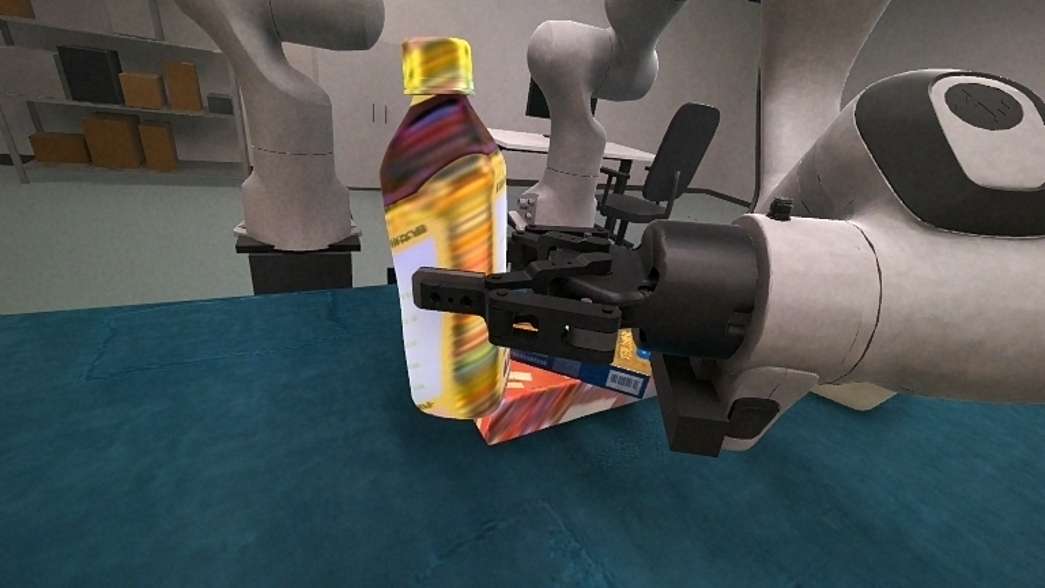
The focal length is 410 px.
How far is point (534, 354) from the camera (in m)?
0.376
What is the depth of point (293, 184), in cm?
59.3
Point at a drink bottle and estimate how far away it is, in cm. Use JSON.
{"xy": [466, 225], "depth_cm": 20.3}
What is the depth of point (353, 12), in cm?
52.2
